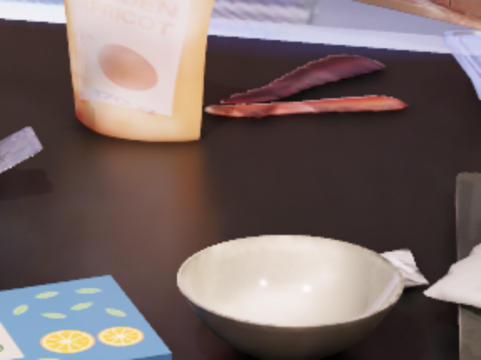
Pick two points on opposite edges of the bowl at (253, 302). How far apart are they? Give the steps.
True size ≈ 16.1 cm
Edge pixels: (187, 300), (397, 300)
Apparent size = 397 − 187 = 210 px
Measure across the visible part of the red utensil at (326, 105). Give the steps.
True size ≈ 17.2 cm
Edge pixels: (207, 112), (403, 102)
Apparent size = √((403 − 207)² + (112 − 102)²) = 196 px
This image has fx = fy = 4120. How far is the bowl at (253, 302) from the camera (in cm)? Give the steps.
Distance = focal length × true size ÷ apparent size = 4120 × 16.1 ÷ 210 = 315.9 cm
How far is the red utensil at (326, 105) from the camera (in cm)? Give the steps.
Distance = focal length × true size ÷ apparent size = 4120 × 17.2 ÷ 196 = 361.6 cm
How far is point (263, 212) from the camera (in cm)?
335.9
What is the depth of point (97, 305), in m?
3.102
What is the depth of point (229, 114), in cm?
354.8
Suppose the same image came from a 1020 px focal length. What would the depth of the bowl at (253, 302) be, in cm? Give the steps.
Distance = focal length × true size ÷ apparent size = 1020 × 16.1 ÷ 210 = 78.2 cm
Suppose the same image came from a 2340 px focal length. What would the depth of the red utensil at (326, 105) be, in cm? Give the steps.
Distance = focal length × true size ÷ apparent size = 2340 × 17.2 ÷ 196 = 205.3 cm
